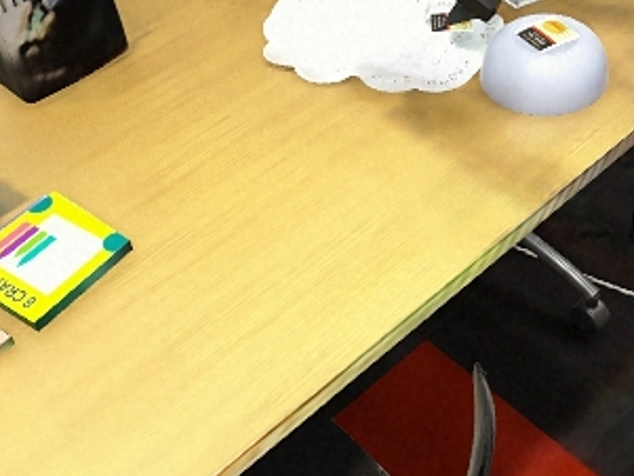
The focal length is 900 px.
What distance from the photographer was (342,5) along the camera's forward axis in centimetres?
136.9

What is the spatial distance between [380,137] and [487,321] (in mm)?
805

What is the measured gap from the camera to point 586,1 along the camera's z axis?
132.6 cm

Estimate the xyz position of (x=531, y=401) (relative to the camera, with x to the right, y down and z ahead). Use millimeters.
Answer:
(408, 308, 1727)

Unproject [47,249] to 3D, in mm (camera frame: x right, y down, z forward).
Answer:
(-320, 13, 1066)

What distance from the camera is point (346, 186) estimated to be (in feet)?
3.64

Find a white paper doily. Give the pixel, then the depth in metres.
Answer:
(422, 66), 1.256 metres

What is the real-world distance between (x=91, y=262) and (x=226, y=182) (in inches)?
7.88

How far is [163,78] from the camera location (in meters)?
1.30

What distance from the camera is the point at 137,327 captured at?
995mm

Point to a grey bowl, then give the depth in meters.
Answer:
(571, 72), 1.132 meters

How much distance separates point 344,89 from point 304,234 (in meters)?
0.28

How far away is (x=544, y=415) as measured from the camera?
170.4cm

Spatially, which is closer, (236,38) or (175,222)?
(175,222)

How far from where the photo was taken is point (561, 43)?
1147 mm

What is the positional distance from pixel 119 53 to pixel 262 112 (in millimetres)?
280

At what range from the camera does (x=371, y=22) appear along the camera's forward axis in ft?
4.39
